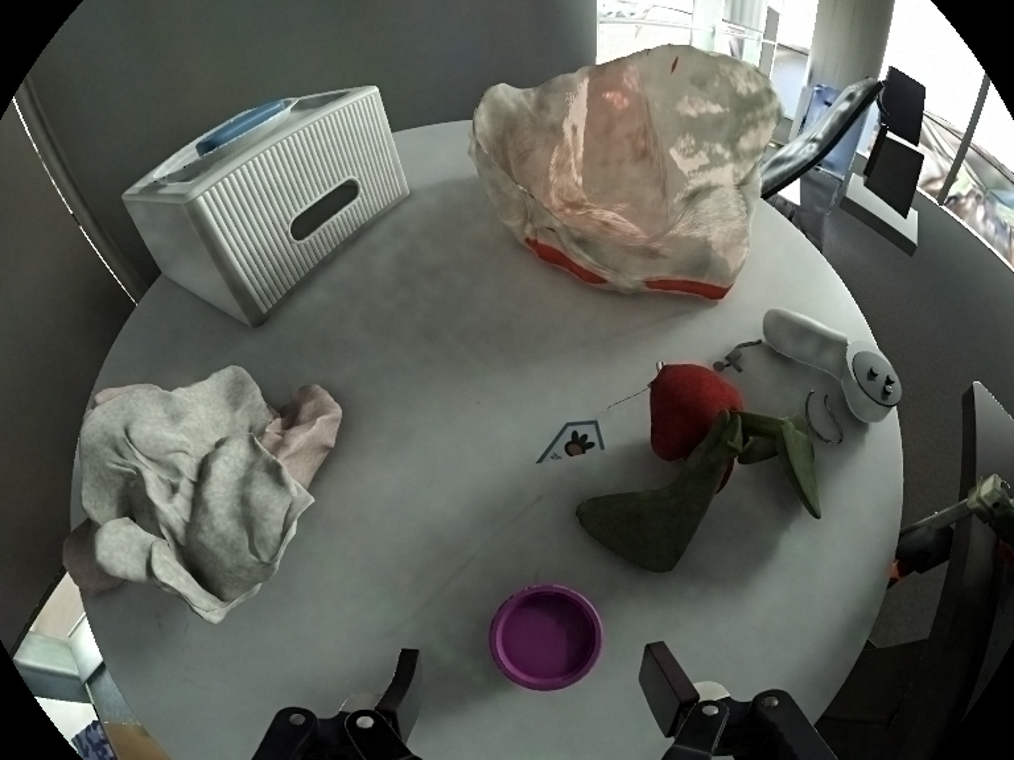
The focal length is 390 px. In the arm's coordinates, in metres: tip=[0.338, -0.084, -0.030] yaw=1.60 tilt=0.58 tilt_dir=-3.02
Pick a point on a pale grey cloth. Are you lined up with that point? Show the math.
Pale grey cloth: at (222, 494)
Going straight down, the gripper lands at: (531, 651)
Gap right in the image ≈ -0.156 m
Gap up in the image ≈ 0.058 m
Image right, in the arm's axes = (cos(yaw), sin(yaw)) = (cos(1.60), sin(1.60)) = (-0.029, 1.000)
Image up, in the arm's axes = (-sin(yaw), cos(yaw)) = (-1.000, -0.029)
Move = gap right × image right + gap up × image up = -0.156 × (-0.029, 1.000) + 0.058 × (-1.000, -0.029) = (-0.053, -0.158) m
New position = tip + move = (0.338, -0.084) + (-0.053, -0.158) = (0.285, -0.242) m
Distance to move = √((-0.053)² + (-0.158)²) = 0.167 m
Lined up (within 0.02 m)? 0.167 ≥ 0.02, so no
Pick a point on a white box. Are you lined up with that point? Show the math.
White box: at (206, 232)
Going straight down, the gripper lands at: (531, 651)
Gap right in the image ≈ -0.277 m
Gap up in the image ≈ 0.272 m
Image right, in the arm's axes = (cos(yaw), sin(yaw)) = (cos(1.60), sin(1.60)) = (-0.029, 1.000)
Image up, in the arm's axes = (-sin(yaw), cos(yaw)) = (-1.000, -0.029)
Move = gap right × image right + gap up × image up = -0.277 × (-0.029, 1.000) + 0.272 × (-1.000, -0.029) = (-0.264, -0.285) m
New position = tip + move = (0.338, -0.084) + (-0.264, -0.285) = (0.074, -0.369) m
Distance to move = √((-0.264)² + (-0.285)²) = 0.388 m
Lined up (within 0.02 m)? 0.388 ≥ 0.02, so no
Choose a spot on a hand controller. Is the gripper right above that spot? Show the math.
Hand controller: at (845, 362)
Going straight down, the gripper lands at: (531, 651)
Gap right in the image ≈ 0.269 m
Gap up in the image ≈ 0.165 m
Image right, in the arm's axes = (cos(yaw), sin(yaw)) = (cos(1.60), sin(1.60)) = (-0.029, 1.000)
Image up, in the arm's axes = (-sin(yaw), cos(yaw)) = (-1.000, -0.029)
Move = gap right × image right + gap up × image up = 0.269 × (-0.029, 1.000) + 0.165 × (-1.000, -0.029) = (-0.173, 0.264) m
New position = tip + move = (0.338, -0.084) + (-0.173, 0.264) = (0.165, 0.180) m
Distance to move = √((-0.173)² + 0.264²) = 0.316 m
Lined up (within 0.02 m)? 0.316 ≥ 0.02, so no
